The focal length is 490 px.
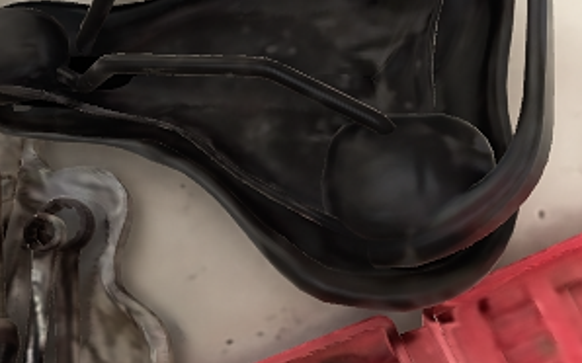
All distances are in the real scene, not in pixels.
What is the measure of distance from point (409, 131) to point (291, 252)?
62mm

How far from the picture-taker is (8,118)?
0.851 feet

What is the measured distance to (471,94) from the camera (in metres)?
0.235

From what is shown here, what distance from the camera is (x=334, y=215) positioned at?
18.2cm

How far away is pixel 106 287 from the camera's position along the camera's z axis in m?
0.226

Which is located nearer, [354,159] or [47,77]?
[354,159]

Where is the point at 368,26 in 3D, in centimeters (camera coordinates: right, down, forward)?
(3.6, -6.8, 23.3)

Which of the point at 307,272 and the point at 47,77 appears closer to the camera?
the point at 307,272

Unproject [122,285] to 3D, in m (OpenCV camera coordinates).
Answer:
(-0.077, 0.050, 0.231)

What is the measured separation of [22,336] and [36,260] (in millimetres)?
37

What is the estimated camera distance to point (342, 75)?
0.742ft

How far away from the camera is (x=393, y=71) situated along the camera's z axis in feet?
0.736

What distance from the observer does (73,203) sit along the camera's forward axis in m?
0.236

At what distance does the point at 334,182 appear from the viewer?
0.182 meters

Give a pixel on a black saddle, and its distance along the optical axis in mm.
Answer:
(366,22), 234 mm

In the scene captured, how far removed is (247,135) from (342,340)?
0.098m

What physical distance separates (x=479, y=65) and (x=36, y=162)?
0.212 m
